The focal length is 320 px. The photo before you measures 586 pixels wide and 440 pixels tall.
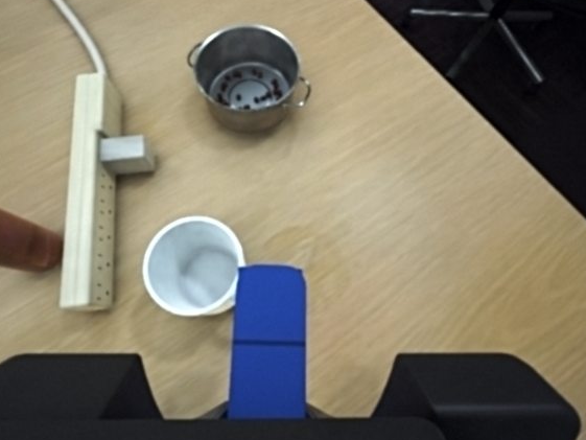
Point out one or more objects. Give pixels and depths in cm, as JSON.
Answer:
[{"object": "metal pot", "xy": [239, 82], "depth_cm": 41.1}, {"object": "grey charger plug", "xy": [141, 152], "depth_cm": 32.8}, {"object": "blue building block", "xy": [270, 391], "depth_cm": 11.7}, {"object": "red sauce bottle", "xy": [10, 241], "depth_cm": 25.8}, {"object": "white mug", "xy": [211, 257], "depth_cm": 33.3}]

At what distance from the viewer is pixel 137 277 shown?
0.327 meters

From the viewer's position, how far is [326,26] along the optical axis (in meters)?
0.451

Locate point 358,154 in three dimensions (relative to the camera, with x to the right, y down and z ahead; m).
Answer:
(0.080, -0.081, 0.391)

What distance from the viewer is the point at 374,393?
31.0 cm

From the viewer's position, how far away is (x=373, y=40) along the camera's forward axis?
0.448 metres

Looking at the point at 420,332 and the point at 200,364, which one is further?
the point at 420,332

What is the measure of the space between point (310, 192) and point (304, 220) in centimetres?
3.4

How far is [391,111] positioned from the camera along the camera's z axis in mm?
413

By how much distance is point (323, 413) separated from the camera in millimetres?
110

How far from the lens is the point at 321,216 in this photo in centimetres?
36.2

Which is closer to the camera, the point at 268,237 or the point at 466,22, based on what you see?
the point at 268,237

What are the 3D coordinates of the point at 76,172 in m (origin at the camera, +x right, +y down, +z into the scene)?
(-0.219, -0.048, 0.308)

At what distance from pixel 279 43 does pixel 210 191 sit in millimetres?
198

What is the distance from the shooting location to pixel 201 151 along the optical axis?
37.7 cm

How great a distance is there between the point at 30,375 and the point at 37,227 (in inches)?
13.08

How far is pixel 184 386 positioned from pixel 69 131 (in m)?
0.327

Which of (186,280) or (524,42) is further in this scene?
(524,42)
